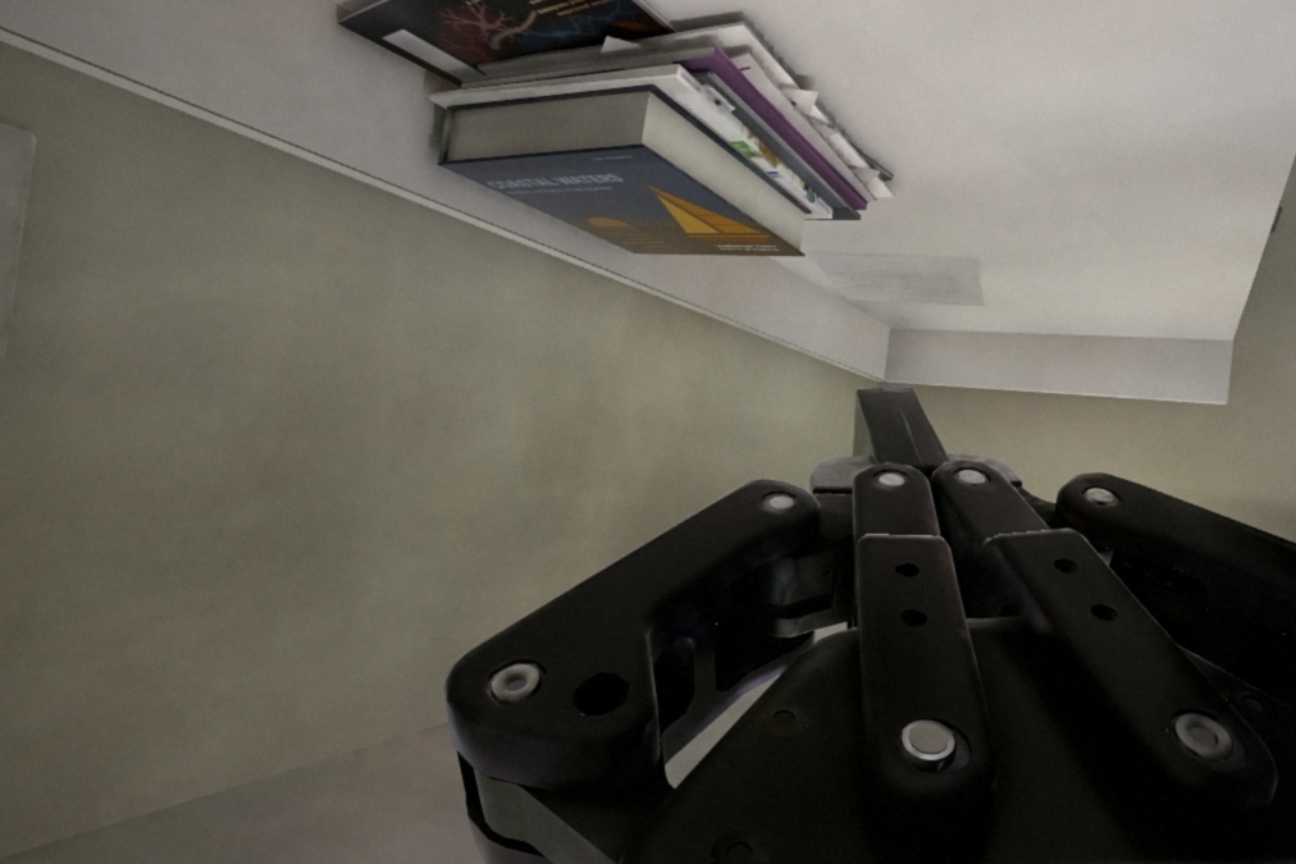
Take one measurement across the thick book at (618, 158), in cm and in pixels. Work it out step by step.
True size ~ 26.7 cm
Edge pixels: (492, 101), (801, 240)
Size in the image = sqrt((801 - 492)**2 + (240 - 101)**2) = 339 px
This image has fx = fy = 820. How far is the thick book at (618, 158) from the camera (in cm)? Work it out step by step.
Distance from the camera = focal length * true size / size in the image = 820 * 26.7 / 339 = 64.6 cm
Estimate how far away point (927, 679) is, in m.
0.08
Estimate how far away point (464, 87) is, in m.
0.60
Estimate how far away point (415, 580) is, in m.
0.66
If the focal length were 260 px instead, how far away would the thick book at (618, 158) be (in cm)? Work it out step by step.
Distance from the camera = focal length * true size / size in the image = 260 * 26.7 / 339 = 20.5 cm
